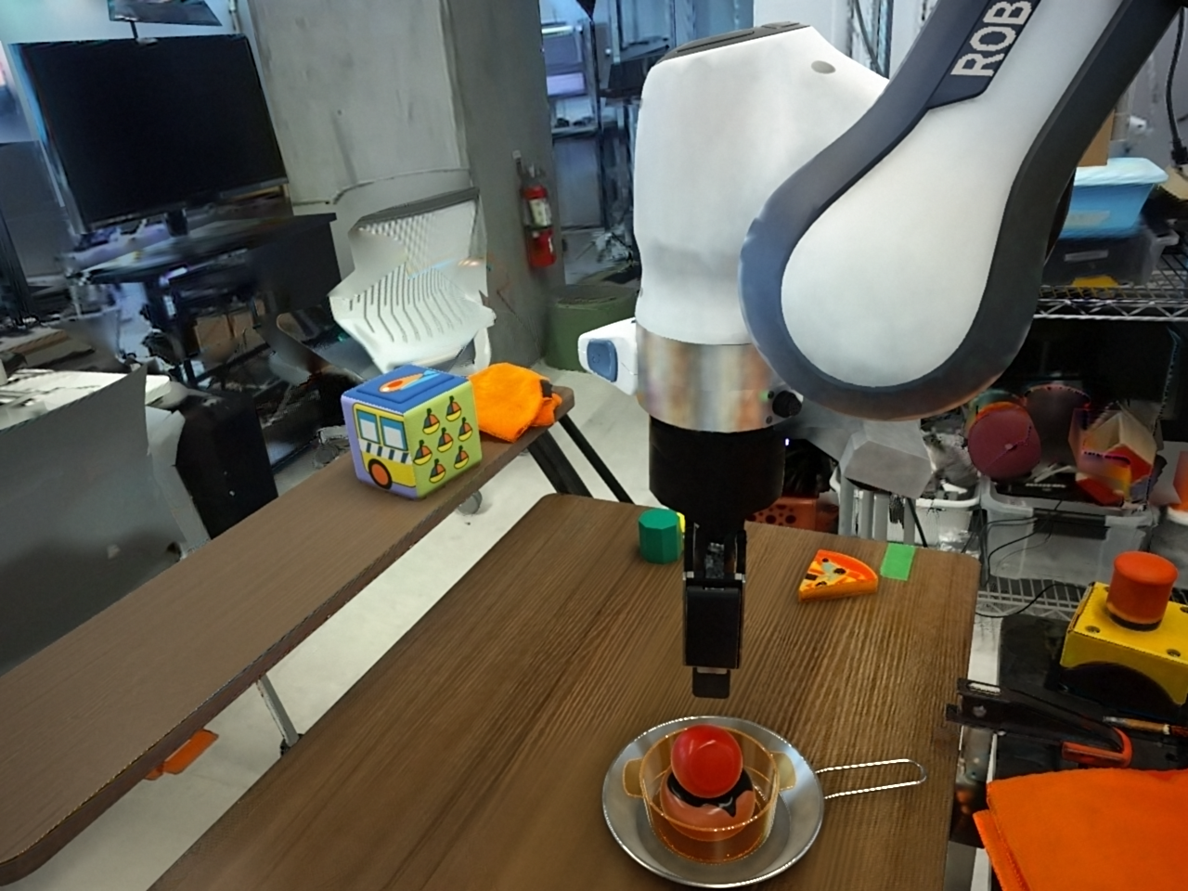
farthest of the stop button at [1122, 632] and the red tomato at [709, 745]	The stop button.
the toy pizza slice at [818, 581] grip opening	2.3 in.
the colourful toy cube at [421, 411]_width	4.2 in.
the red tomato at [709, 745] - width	1.7 in.
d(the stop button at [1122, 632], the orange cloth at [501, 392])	21.7 in.
